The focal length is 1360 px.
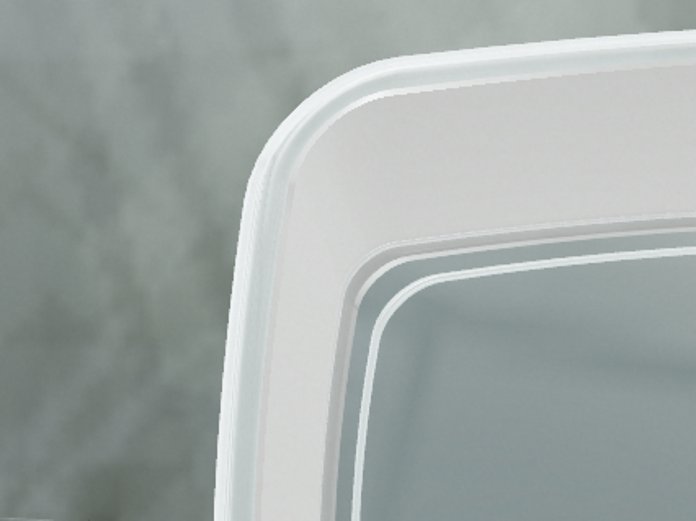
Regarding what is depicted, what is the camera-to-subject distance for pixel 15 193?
0.262 meters

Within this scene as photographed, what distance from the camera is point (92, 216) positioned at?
0.260m

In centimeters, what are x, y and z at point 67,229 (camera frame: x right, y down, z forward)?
(-5.3, -0.6, 26.0)

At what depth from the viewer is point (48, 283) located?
25.7 cm

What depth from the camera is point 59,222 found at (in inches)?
10.24

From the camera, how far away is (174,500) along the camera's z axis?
0.811 feet

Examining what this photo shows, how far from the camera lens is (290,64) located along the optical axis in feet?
0.872

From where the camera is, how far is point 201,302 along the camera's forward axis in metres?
0.255

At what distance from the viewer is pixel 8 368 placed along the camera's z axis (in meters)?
0.254

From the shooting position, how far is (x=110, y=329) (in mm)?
255
